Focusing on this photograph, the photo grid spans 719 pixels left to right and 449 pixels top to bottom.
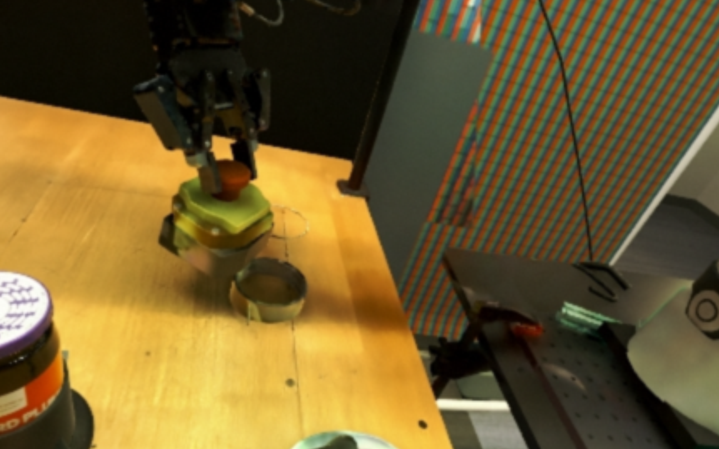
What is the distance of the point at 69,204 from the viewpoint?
558 mm

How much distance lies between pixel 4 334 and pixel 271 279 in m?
0.319

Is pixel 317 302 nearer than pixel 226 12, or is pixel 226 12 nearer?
pixel 226 12

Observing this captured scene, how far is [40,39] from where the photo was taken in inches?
28.85

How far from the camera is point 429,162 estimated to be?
1.226m

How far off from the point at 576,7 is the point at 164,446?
1169 mm

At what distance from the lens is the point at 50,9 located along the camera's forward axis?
72.1 centimetres

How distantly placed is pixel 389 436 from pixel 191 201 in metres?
0.282

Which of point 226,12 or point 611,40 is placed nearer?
point 226,12

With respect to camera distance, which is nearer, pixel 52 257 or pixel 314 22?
pixel 52 257

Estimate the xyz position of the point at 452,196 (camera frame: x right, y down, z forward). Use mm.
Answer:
(256, -78, 1298)

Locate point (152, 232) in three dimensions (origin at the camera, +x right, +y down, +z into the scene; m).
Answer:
(-0.253, 0.010, 0.560)

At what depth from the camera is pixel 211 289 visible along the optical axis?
0.510 meters

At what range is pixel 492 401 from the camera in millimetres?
1624

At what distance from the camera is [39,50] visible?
73.8 cm

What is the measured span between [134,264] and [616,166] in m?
1.306

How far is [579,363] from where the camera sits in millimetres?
597
